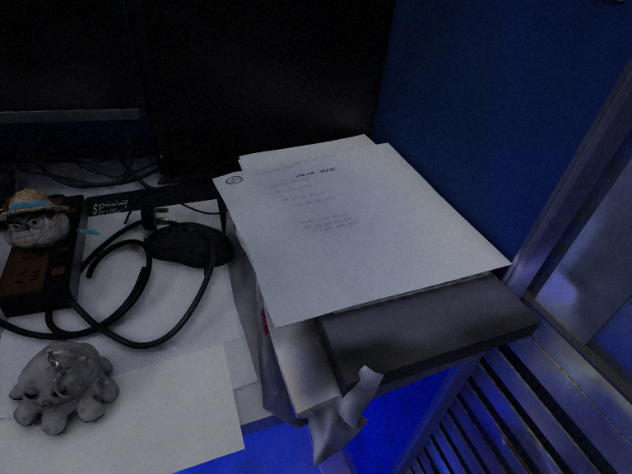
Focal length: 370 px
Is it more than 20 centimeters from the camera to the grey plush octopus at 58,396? yes
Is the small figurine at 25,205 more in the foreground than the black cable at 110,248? yes
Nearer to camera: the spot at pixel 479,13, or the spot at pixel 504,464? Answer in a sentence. The closer one is the spot at pixel 479,13.
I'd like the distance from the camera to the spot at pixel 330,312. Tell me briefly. Maybe 32.3 centimeters.
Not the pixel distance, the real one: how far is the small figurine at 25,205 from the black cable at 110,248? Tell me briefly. Around 10.8 centimeters.
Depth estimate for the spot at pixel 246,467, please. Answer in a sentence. It's about 97.9 centimeters away.
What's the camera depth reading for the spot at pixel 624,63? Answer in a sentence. It's 27.4 centimeters away.
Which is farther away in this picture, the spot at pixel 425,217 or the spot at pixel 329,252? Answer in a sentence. The spot at pixel 425,217 is further away.
